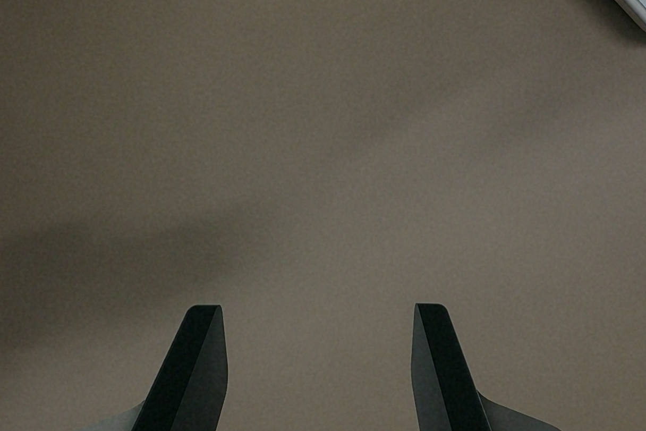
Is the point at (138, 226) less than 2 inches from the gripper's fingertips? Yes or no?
No

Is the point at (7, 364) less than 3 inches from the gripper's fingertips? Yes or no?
No

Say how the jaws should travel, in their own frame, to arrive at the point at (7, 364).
4.8 inches to the left, then 2.4 inches down, then 2.3 inches forward

